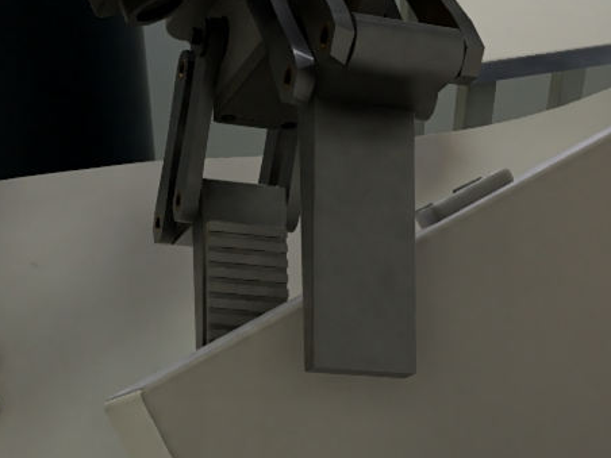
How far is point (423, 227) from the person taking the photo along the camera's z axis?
36.3 cm

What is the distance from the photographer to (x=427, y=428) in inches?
12.81

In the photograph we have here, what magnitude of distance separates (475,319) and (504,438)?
1.19 inches

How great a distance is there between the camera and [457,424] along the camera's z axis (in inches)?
12.96

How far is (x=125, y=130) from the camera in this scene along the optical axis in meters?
0.98

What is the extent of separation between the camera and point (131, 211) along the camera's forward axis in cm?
65.7

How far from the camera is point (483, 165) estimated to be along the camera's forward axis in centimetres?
68.6

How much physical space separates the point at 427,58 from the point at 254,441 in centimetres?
9.6

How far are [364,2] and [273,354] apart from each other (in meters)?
0.08

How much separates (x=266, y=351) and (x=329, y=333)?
0.04m

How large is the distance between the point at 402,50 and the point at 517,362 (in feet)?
0.34

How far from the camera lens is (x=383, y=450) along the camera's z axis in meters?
0.32

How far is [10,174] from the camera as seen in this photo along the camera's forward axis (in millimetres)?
970

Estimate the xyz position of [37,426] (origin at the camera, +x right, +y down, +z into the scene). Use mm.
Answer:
(-111, 81, 550)

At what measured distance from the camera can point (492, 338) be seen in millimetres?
339

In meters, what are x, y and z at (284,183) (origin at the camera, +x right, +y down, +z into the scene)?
(-0.006, -0.012, 0.368)

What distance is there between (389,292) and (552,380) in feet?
0.26

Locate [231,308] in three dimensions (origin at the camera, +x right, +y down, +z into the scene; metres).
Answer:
(-0.019, 0.020, 0.345)
